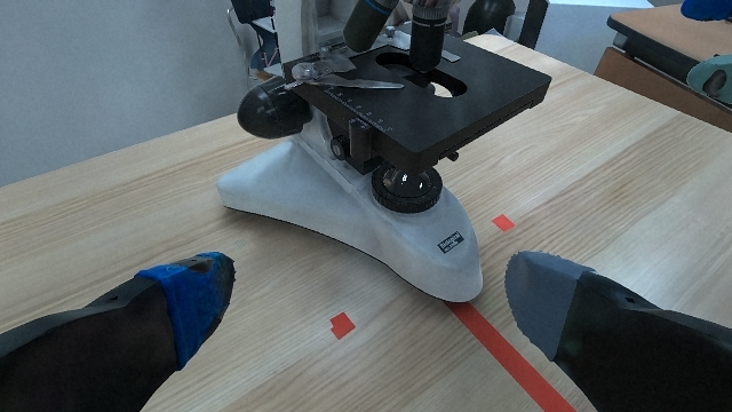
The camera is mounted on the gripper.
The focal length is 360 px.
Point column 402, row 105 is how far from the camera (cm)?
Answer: About 23 cm.
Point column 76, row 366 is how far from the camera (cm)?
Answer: About 7 cm.
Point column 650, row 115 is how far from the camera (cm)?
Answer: About 57 cm.
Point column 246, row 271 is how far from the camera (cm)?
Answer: About 36 cm.
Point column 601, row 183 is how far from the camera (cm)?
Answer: About 45 cm.
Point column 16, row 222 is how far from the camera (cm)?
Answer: About 40 cm.
